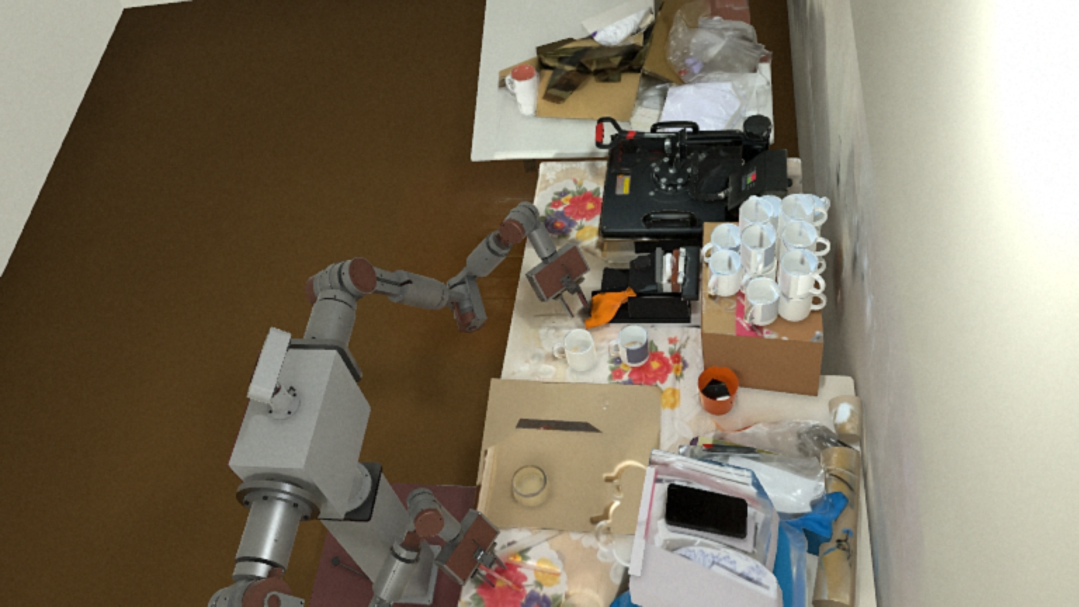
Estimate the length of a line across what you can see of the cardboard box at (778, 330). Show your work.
Actual size ≈ 29.2 cm
Edges: (701, 321), (823, 336)
Size in pixels = sqrt((823 - 701)^2 + (336 - 321)^2) = 123 px
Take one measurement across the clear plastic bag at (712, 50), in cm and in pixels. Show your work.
Actual size ≈ 34.1 cm
Edges: (664, 46), (764, 55)
Size in pixels = sqrt((764 - 664)^2 + (55 - 46)^2) = 100 px
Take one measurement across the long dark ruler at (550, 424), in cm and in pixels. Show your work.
Actual size ≈ 21.1 cm
Edges: (517, 423), (595, 427)
Size in pixels = sqrt((595 - 517)^2 + (427 - 423)^2) = 78 px
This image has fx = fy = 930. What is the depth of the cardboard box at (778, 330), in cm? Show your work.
Depth = focal length * actual size / size in pixels = 930 * 29.2 / 123 = 220.8 cm
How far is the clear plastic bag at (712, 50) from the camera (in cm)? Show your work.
Depth = focal length * actual size / size in pixels = 930 * 34.1 / 100 = 317.1 cm
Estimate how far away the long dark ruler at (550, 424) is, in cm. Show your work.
Depth = focal length * actual size / size in pixels = 930 * 21.1 / 78 = 251.6 cm
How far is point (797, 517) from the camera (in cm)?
213.8
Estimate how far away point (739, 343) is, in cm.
229.5
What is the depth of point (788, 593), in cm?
198.5
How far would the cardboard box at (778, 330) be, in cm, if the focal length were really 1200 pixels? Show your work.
Depth = focal length * actual size / size in pixels = 1200 * 29.2 / 123 = 284.9 cm
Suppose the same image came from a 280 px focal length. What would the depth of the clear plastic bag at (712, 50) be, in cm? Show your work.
Depth = focal length * actual size / size in pixels = 280 * 34.1 / 100 = 95.5 cm
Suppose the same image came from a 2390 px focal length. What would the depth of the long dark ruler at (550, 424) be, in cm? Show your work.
Depth = focal length * actual size / size in pixels = 2390 * 21.1 / 78 = 646.5 cm
